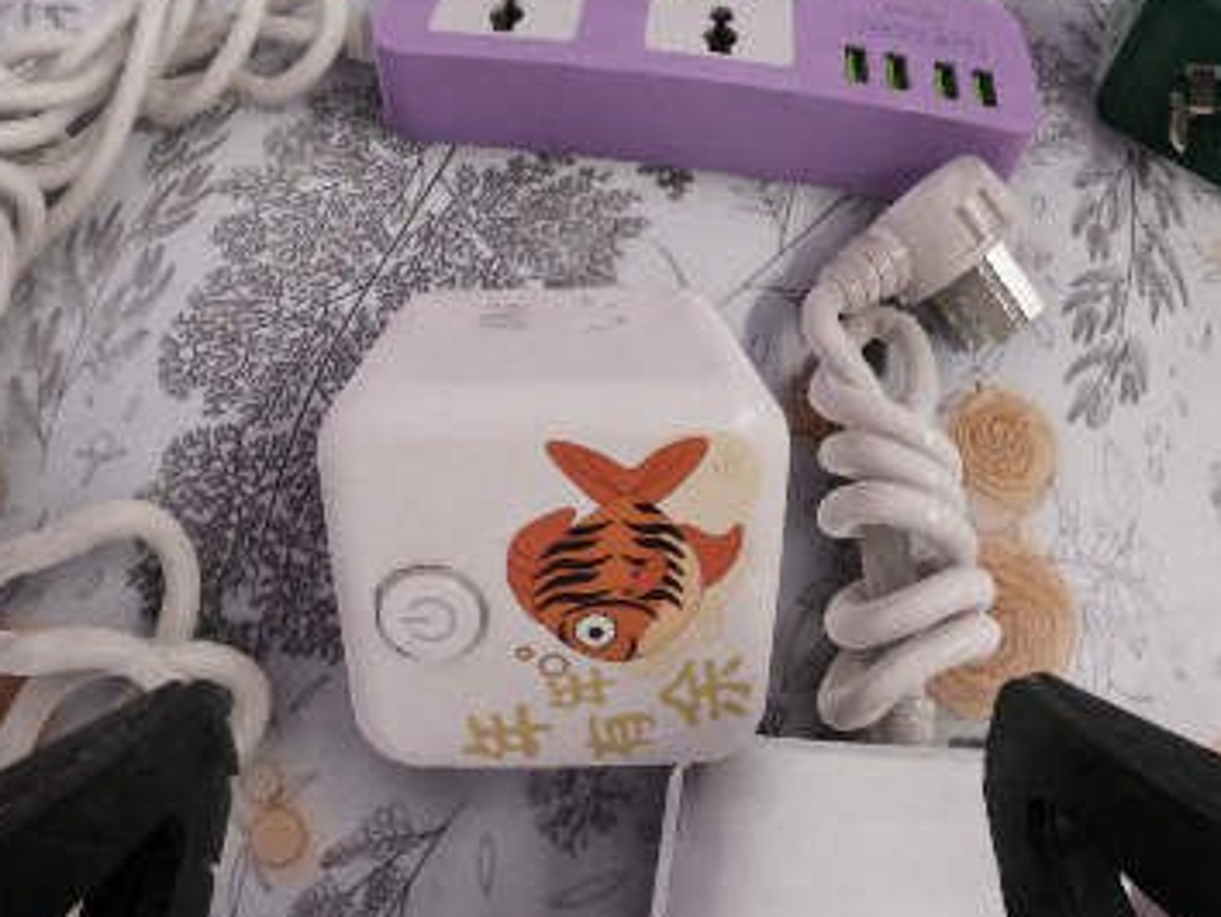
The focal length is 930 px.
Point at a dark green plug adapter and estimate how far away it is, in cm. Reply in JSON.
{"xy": [1181, 39], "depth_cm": 19.1}
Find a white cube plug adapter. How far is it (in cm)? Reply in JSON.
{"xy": [612, 494], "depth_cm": 10.7}
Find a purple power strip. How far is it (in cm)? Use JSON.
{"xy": [781, 98], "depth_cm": 19.3}
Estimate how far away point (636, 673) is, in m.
0.115
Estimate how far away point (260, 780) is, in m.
0.156
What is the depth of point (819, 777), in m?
0.128
